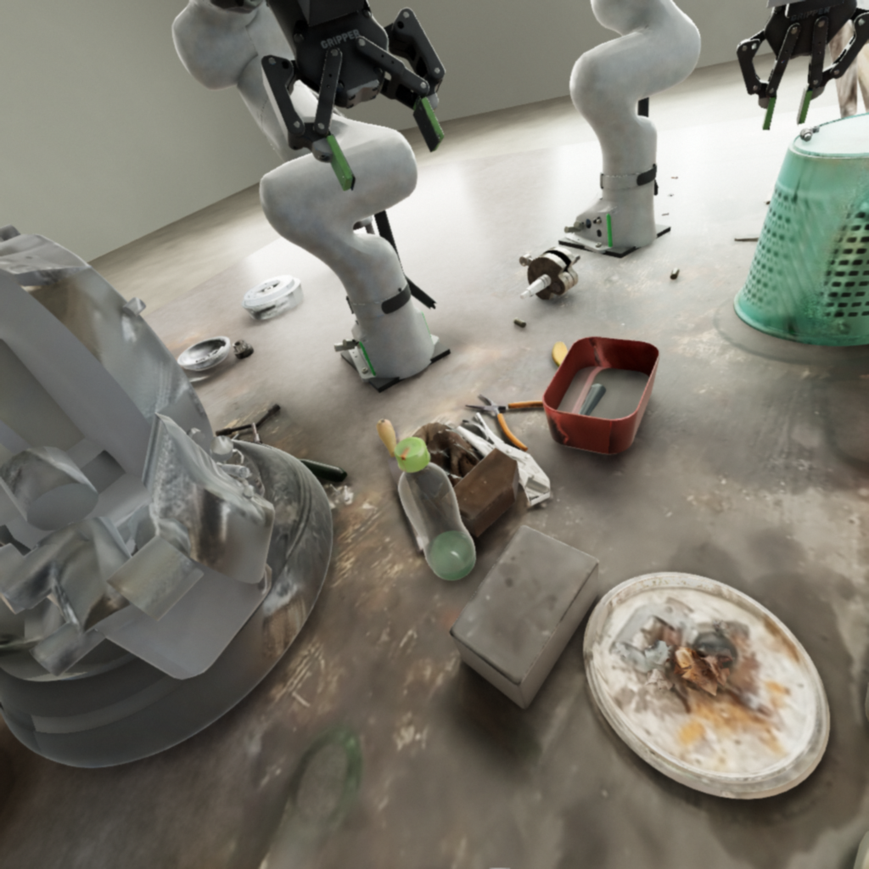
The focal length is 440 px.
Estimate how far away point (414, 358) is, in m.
0.853
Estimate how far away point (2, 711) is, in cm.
44.4
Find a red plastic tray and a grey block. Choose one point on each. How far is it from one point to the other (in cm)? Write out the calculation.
Red plastic tray: pixel (624, 359), depth ≈ 67.7 cm
Grey block: pixel (538, 609), depth ≈ 40.7 cm
Difference in the image plane ≈ 34.2 cm
Depth difference = 67.7 - 40.7 = 27.0 cm
Total distance = √(difference in the image plane² + depth difference²) = √(34.2² + 27.0²) = 43.6 cm
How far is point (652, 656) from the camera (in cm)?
40.1
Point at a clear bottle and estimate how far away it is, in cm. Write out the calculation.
Location: (439, 541)
Opposite edges: (416, 530), (459, 513)
Span in pixels = √((459 - 416)² + (530 - 513)²) = 46 px
True span ≈ 4.9 cm
Distance from the camera = focal length · true span / span in pixels = 440 · 4.9 / 46 = 46.9 cm
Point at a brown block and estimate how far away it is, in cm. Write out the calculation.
Location: (474, 489)
Opposite edges: (469, 471), (506, 509)
Span in pixels = √((506 - 469)² + (509 - 471)²) = 53 px
True span ≈ 6.7 cm
Distance from the camera = focal length · true span / span in pixels = 440 · 6.7 / 53 = 55.6 cm
